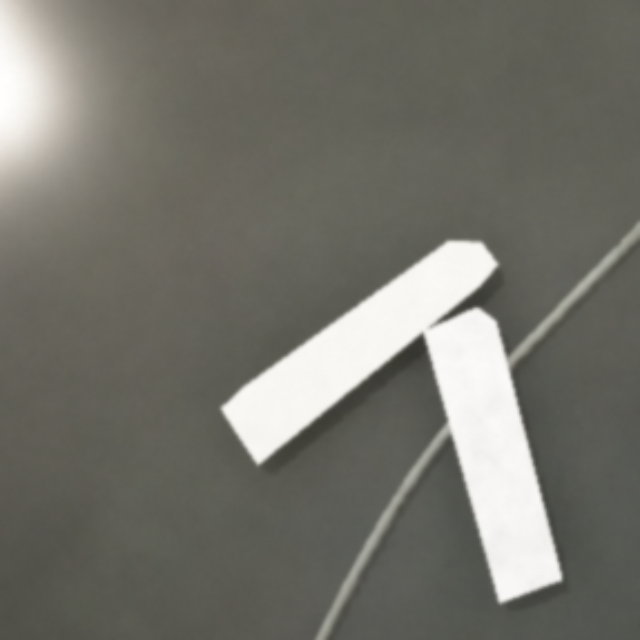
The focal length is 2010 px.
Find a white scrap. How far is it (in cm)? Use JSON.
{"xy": [440, 277], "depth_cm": 21.3}
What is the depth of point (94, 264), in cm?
21.8
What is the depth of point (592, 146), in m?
0.218
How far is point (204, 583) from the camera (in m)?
0.212
